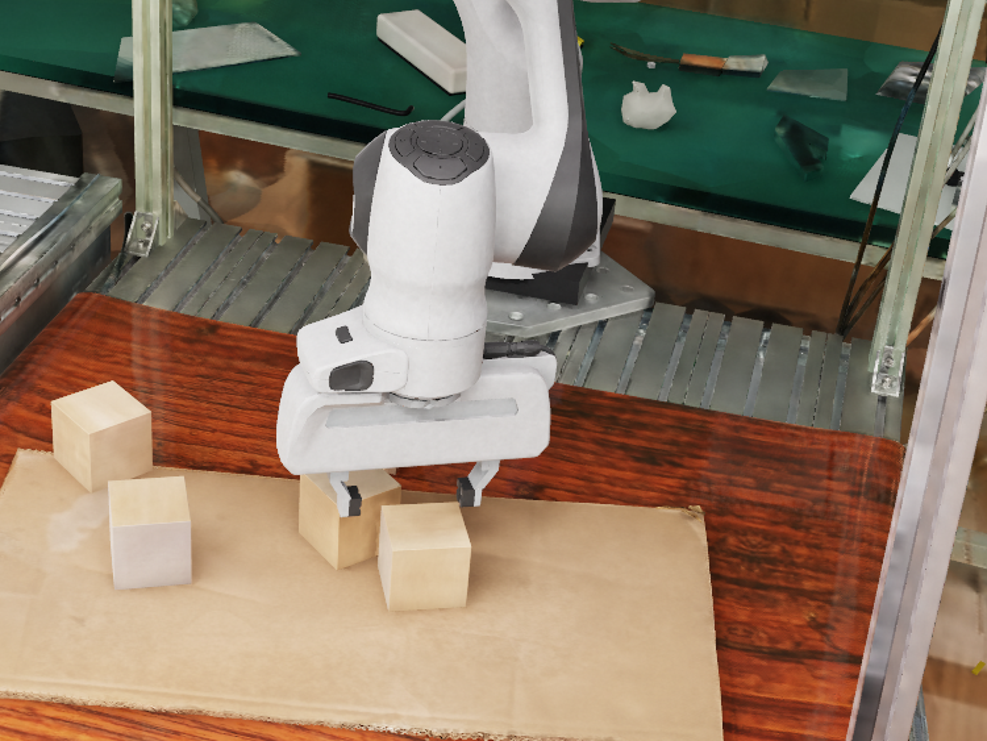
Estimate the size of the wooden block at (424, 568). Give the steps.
Actual size ≈ 8.0 cm
Endpoints: (421, 504), (427, 609)
Size in the image = √((427 − 421)² + (609 − 504)²) = 105 px
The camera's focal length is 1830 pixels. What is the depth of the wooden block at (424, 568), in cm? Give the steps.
Distance from the camera = focal length × actual size / size in the image = 1830 × 8.0 / 105 = 139.4 cm
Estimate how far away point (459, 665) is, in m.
1.343
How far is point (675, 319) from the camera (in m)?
1.847
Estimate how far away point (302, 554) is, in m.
1.446
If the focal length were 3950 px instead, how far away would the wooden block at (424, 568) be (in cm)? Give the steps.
Distance from the camera = focal length × actual size / size in the image = 3950 × 8.0 / 105 = 301.0 cm
